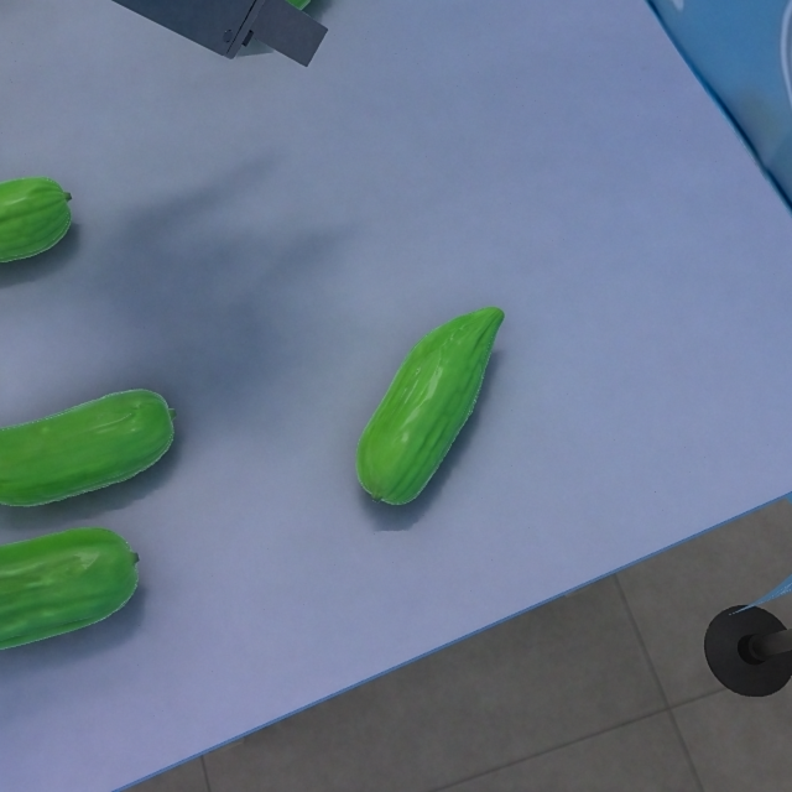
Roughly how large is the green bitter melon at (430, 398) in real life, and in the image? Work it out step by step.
Physical size ≈ 12.9 cm
Opposite edges: (372, 499), (482, 308)
Size in pixels = √((482 − 372)² + (499 − 308)²) = 220 px
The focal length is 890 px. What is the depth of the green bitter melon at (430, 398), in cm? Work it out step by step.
Depth = focal length × physical size / size in pixels = 890 × 12.9 / 220 = 52.2 cm
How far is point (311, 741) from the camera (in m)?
1.16
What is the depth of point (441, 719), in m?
1.17
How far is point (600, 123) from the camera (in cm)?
62.1
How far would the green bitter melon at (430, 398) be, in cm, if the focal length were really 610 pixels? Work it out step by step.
Depth = focal length × physical size / size in pixels = 610 × 12.9 / 220 = 35.8 cm
